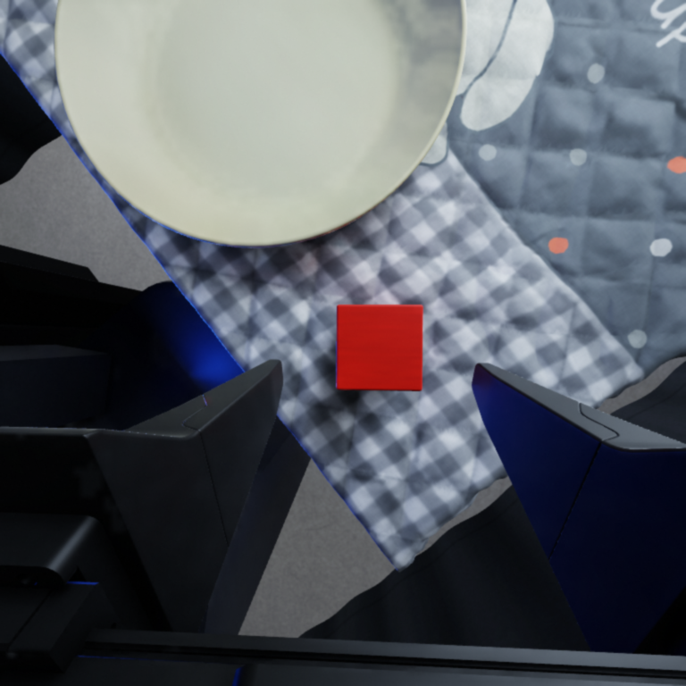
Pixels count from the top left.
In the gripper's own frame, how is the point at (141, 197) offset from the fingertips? The hand-frame displacement from the fingertips to the point at (141, 197) is 0.11m to the left, 0.06m up and 0.07m forward.
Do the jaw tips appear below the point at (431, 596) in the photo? No.
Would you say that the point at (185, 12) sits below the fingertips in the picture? No.
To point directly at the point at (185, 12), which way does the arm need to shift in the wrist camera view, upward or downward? Go up to aim at the point at (185, 12).
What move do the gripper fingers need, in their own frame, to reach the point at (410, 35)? The move is 0.02m to the right, 0.14m up and 0.11m forward.
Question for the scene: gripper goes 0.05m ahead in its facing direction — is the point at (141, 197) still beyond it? yes
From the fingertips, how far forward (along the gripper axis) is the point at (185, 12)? Roughly 0.13m ahead of the tips.
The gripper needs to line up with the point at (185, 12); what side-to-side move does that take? Roughly 0.10m to the left.
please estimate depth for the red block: Somewhere near 0.11m.
